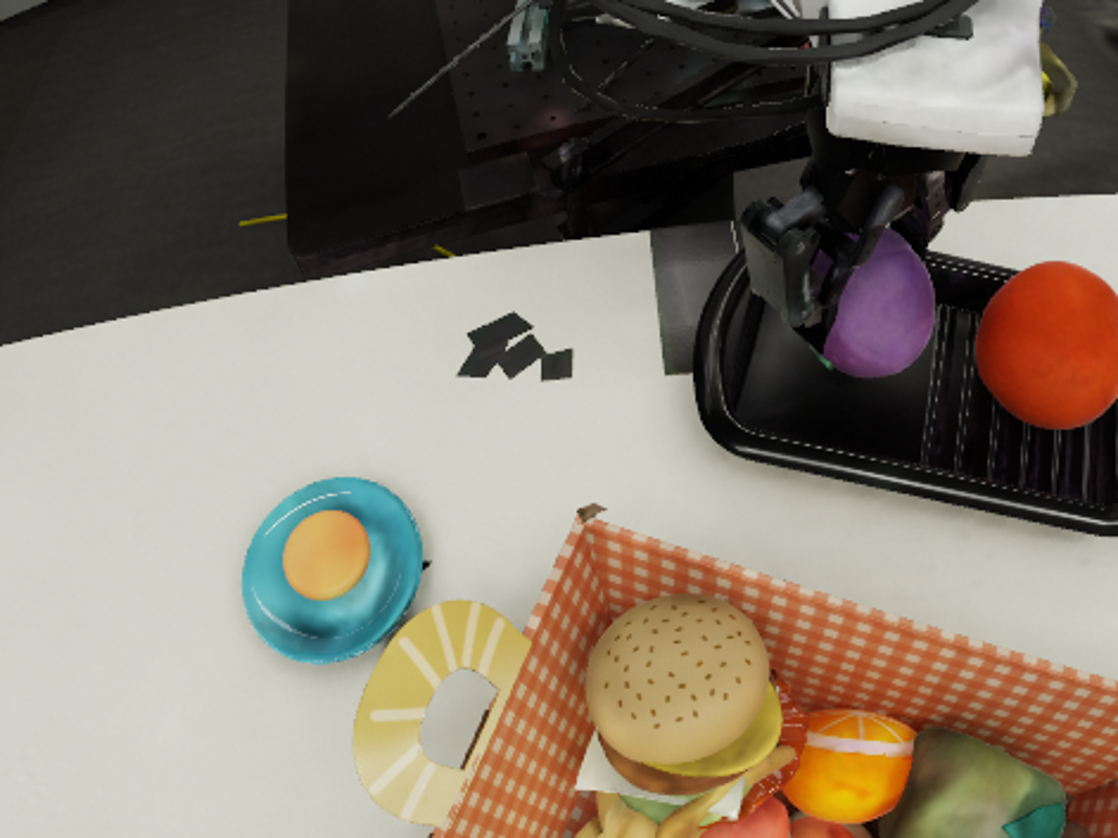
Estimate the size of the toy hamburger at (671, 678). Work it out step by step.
Physical span ~ 6.4 cm
Edges: (586, 678), (769, 678)
Span in pixels = 769 - 586 = 183 px
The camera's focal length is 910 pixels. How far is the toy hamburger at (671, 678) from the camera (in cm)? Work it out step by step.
Distance from the camera = focal length * physical span / span in pixels = 910 * 6.4 / 183 = 31.8 cm
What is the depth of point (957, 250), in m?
0.524
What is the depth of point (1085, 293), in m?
0.399
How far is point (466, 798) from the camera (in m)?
0.286
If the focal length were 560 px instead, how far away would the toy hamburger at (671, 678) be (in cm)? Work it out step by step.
Distance from the camera = focal length * physical span / span in pixels = 560 * 6.4 / 183 = 19.6 cm
